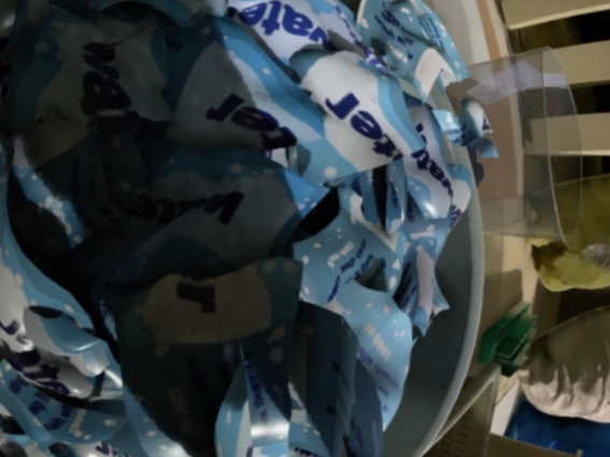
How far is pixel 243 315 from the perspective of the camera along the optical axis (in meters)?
0.07

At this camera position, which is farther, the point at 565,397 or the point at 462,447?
the point at 565,397

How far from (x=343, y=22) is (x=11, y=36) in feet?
0.39

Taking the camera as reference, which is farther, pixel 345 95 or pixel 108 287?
pixel 345 95

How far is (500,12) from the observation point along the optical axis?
0.57 m

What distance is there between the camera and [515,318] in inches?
23.42

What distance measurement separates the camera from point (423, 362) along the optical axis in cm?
22.9

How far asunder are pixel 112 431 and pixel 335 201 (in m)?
0.11

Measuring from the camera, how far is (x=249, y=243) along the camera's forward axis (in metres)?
0.08

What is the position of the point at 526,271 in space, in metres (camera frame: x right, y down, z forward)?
(0.580, 0.115, 0.674)

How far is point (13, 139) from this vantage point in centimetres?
5.1

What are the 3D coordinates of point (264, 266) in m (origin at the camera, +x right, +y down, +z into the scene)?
(-0.009, 0.009, 0.072)

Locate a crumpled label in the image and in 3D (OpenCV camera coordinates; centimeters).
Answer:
(457, 131), at (8.7, -5.5, 15.8)

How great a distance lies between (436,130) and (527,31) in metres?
1.03

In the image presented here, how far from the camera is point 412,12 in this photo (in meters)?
0.13

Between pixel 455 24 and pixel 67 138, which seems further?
pixel 455 24

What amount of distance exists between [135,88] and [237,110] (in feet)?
0.10

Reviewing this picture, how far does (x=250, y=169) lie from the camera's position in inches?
3.17
